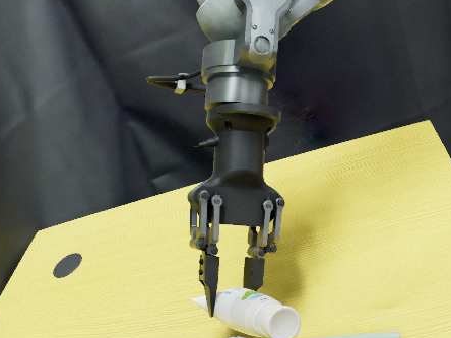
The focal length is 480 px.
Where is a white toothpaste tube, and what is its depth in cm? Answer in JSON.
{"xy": [245, 313], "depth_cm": 38.2}
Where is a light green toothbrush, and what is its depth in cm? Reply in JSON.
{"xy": [374, 337], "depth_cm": 44.3}
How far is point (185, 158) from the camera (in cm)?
130.6
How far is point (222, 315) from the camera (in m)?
0.434
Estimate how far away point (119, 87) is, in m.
1.162
